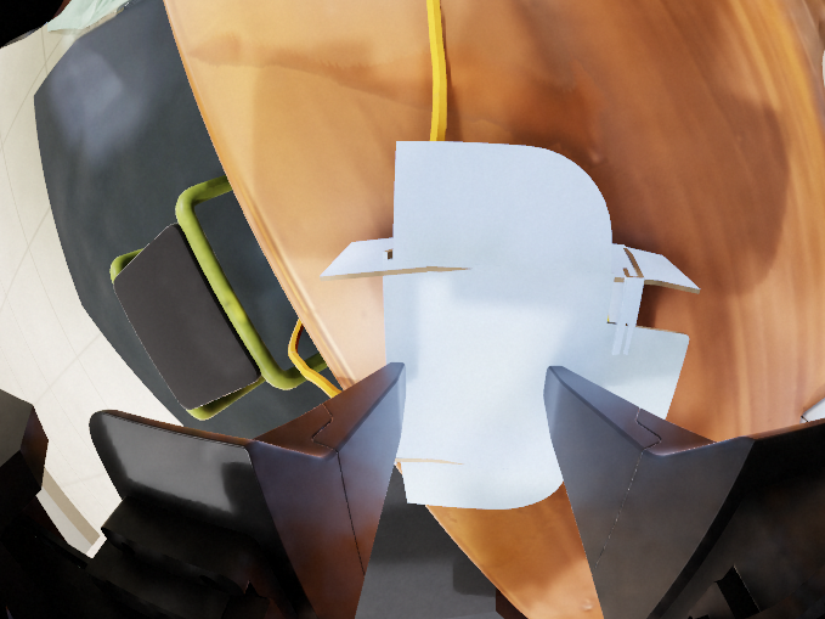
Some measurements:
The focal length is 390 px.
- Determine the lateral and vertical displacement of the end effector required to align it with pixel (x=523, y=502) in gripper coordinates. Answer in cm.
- right 1.9 centimetres, down 5.9 centimetres
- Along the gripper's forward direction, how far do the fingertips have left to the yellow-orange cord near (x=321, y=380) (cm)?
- approximately 3.6 centimetres
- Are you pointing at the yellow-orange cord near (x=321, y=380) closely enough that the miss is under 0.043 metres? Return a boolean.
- false
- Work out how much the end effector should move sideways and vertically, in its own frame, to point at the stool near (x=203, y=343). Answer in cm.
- left 31.0 centimetres, down 11.7 centimetres
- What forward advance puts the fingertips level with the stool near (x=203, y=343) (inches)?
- approximately 10.6 inches
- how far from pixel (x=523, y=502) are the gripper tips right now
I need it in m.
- approximately 0.062 metres
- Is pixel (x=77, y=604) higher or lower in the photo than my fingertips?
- lower
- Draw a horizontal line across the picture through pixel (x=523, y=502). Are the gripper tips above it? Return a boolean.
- true
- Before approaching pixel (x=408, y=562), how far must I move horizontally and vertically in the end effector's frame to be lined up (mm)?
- left 49 millimetres, down 251 millimetres
